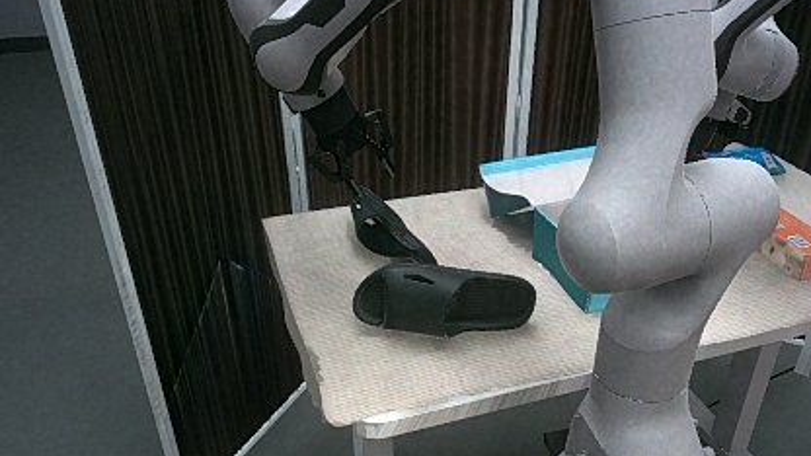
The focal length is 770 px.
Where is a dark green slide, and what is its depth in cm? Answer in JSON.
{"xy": [425, 312], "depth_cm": 111.6}
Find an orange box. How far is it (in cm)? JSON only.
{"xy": [808, 262], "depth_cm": 134.1}
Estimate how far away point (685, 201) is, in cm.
72.2
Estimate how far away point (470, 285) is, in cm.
115.7
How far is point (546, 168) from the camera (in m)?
1.546
